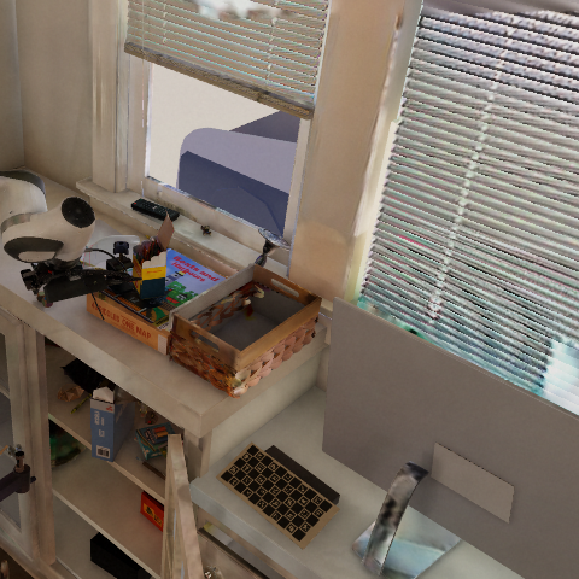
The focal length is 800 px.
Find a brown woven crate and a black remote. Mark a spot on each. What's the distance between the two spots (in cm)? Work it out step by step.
Brown woven crate: pixel (256, 327), depth ≈ 185.5 cm
Black remote: pixel (158, 214), depth ≈ 210.8 cm
Offset across the image ≈ 37.8 cm
Depth offset = 210.8 − 185.5 = 25.3 cm
Straight-line distance = √(offset across the image² + depth offset²) = √(37.8² + 25.3²) = 45.5 cm
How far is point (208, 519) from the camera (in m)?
1.775
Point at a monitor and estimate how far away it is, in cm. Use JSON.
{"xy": [486, 439], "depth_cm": 144.3}
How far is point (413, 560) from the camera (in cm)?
158.4
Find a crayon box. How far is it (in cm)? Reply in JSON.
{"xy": [152, 269], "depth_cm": 177.9}
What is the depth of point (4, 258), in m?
2.036
